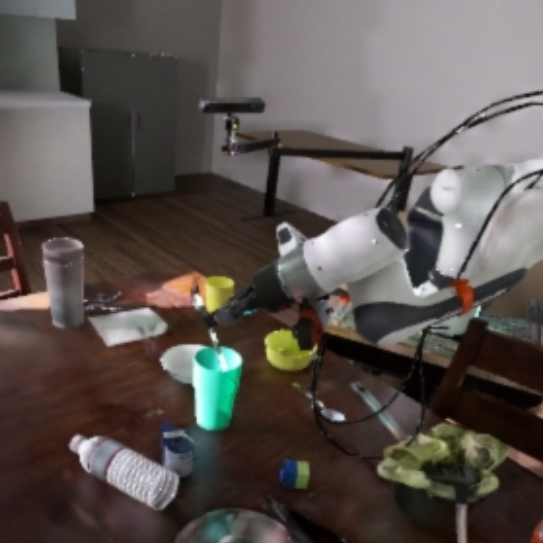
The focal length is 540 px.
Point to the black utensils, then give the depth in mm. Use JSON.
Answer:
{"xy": [304, 522], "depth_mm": 789}

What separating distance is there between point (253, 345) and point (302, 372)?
152 mm

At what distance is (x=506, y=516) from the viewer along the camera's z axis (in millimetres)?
874

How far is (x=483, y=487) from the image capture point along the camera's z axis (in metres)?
0.785

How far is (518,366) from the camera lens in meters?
1.074

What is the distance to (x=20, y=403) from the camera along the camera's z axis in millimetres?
983

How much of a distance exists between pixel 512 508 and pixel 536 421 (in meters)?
0.212

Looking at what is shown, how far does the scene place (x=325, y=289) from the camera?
0.822 meters

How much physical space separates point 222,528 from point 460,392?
1.961 feet

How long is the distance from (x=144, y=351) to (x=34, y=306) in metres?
0.359

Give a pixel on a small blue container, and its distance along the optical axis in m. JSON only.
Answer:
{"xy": [178, 456], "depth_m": 0.837}

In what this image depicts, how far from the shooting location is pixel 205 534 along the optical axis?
74.8 cm

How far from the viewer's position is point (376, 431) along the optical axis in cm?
104.4

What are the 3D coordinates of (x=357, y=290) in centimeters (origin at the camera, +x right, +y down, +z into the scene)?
(13.0, 3.5, 85.0)

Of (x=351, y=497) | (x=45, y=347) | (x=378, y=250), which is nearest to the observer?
(x=378, y=250)

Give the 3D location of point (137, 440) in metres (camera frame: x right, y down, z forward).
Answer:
(-0.242, 0.307, 0.929)

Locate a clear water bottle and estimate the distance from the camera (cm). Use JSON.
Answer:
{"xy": [98, 452], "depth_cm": 80.9}

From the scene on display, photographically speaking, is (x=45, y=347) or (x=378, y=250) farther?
(x=45, y=347)

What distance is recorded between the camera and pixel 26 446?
87.8 cm
